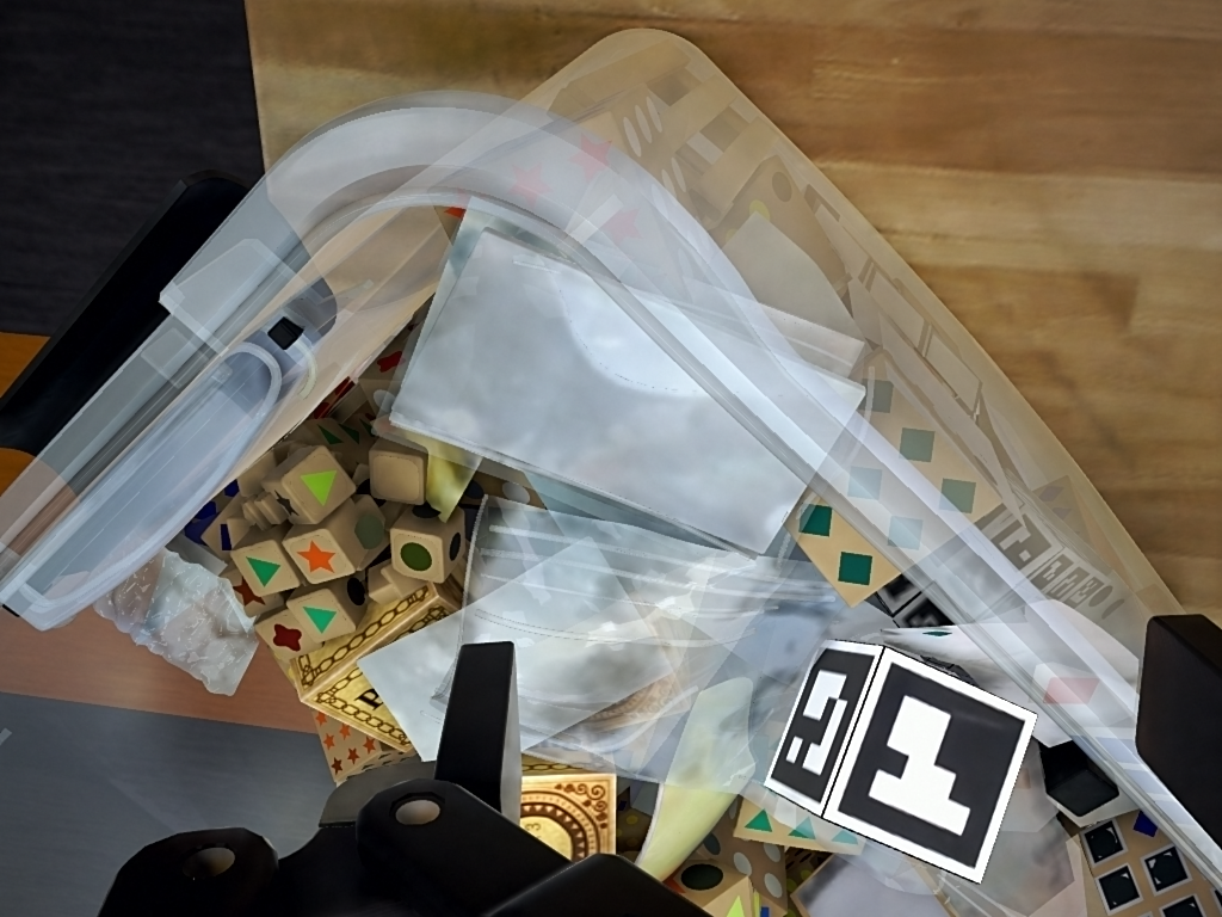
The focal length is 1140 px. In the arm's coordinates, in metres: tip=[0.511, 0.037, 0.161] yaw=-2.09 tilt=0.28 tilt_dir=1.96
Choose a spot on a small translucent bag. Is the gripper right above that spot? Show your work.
Small translucent bag: at (191, 638)
Going straight down, the gripper lands at: (802, 206)
Error right in the image ≈ -0.187 m
Error up in the image ≈ -0.116 m
Image right, in the arm's axes = (cos(yaw), sin(yaw)) = (cos(-2.09), sin(-2.09)) = (-0.496, -0.868)
Image up, in the arm's axes = (-sin(yaw), cos(yaw)) = (0.868, -0.496)
Move = error right * image right + error up * image up = -0.187 * (-0.496, -0.868) + (-0.116) * (0.868, -0.496) = (-0.008, 0.220) m
New position = tip + move = (0.511, 0.037) + (-0.008, 0.220) = (0.503, 0.257) m
Distance to move = sqrt((-0.008)^2 + 0.220^2) = 0.220 m
Lined up (within 0.02 m)? 0.220 >= 0.02, so no
